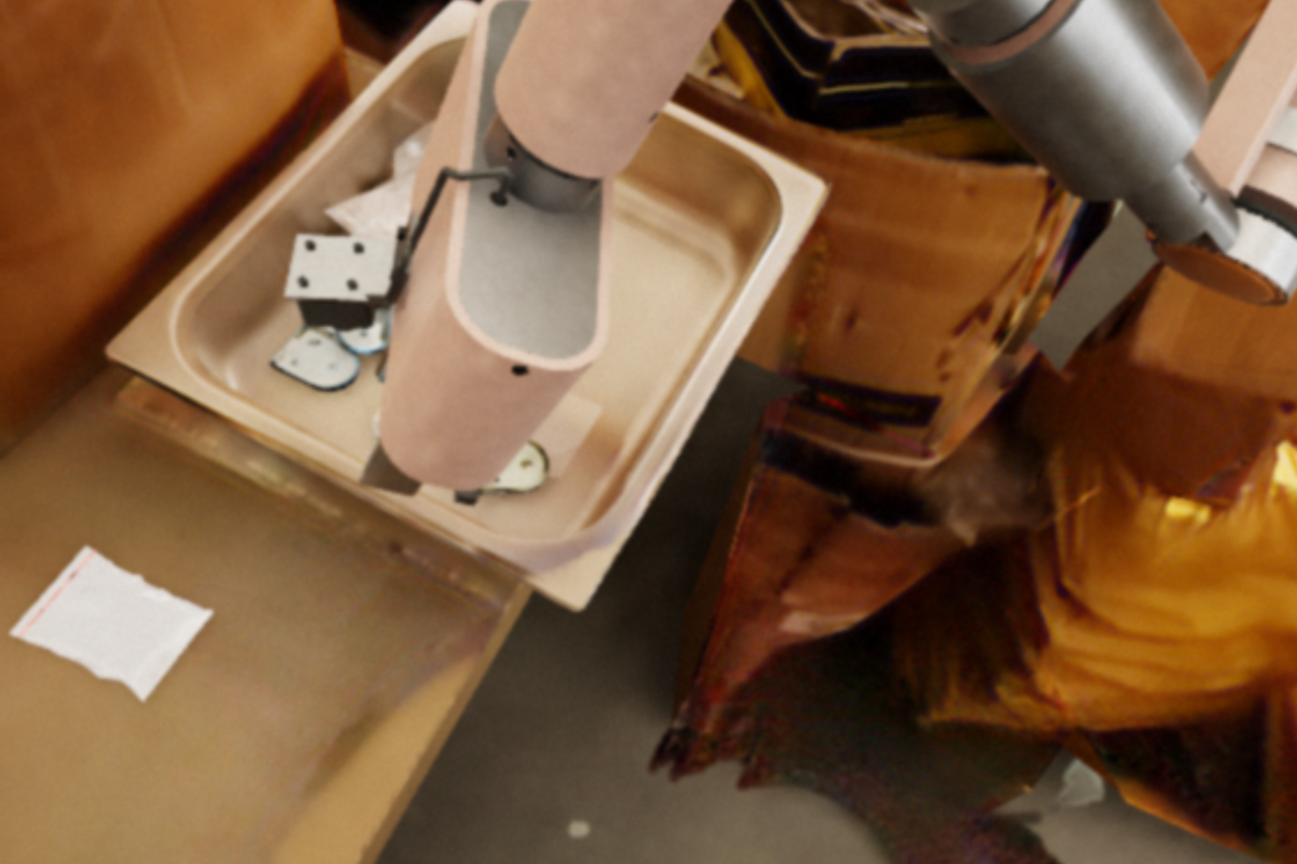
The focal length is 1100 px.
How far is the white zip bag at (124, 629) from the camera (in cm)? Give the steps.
True size ≈ 7.2 cm
Edge pixels: (48, 590), (178, 657)
Size in the image = √((178 - 48)² + (657 - 590)²) = 146 px
Depth = focal length · true size / size in the image = 1100 · 7.2 / 146 = 54.2 cm
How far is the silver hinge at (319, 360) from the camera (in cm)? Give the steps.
True size ≈ 4.5 cm
Edge pixels: (285, 343), (356, 379)
Size in the image = √((356 - 285)² + (379 - 343)²) = 80 px
Depth = focal length · true size / size in the image = 1100 · 4.5 / 80 = 61.9 cm
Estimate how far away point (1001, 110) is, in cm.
35.8
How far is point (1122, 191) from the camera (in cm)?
39.1
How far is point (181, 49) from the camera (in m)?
0.516
